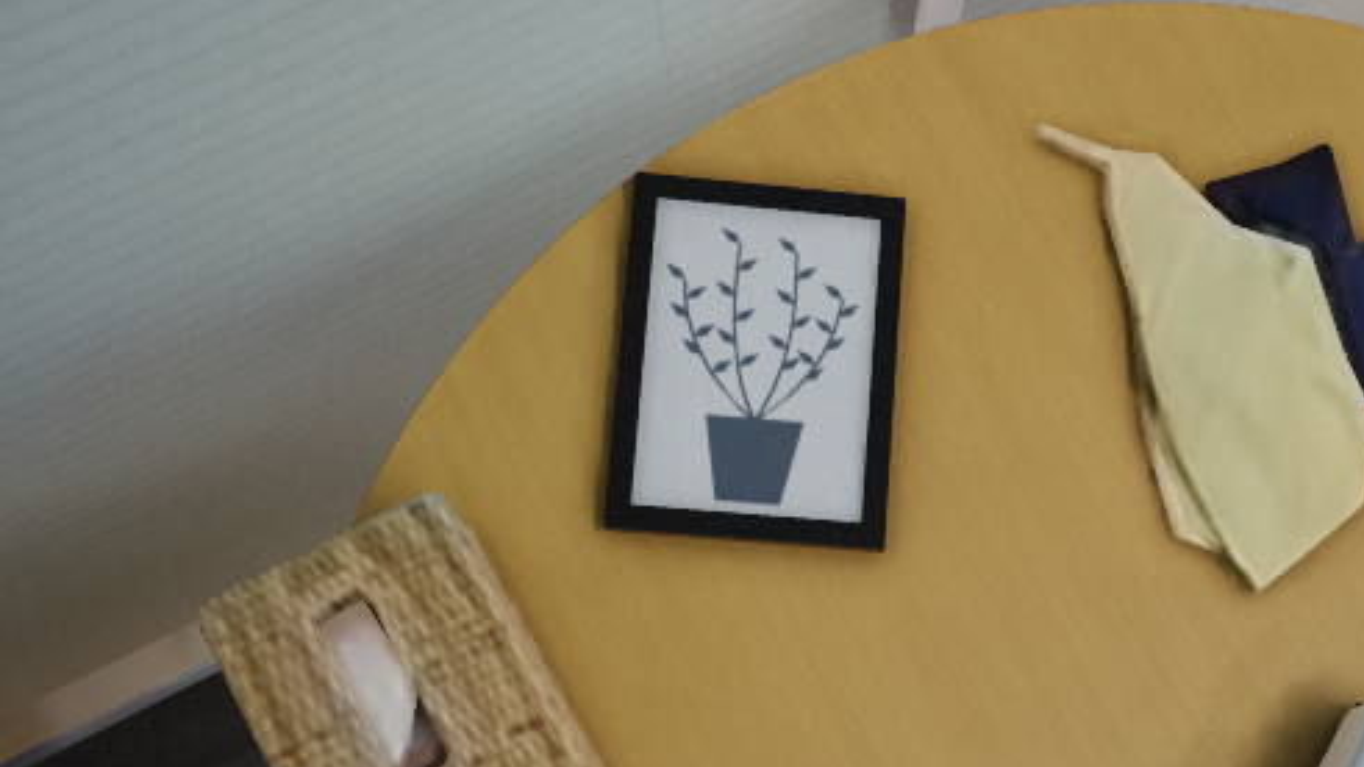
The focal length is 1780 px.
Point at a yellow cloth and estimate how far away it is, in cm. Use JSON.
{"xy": [1243, 432], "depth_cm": 100.5}
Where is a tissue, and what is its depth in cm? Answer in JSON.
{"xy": [384, 715], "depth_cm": 86.1}
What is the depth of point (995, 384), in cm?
102.4
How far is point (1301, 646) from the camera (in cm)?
98.9
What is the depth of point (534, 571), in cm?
97.9
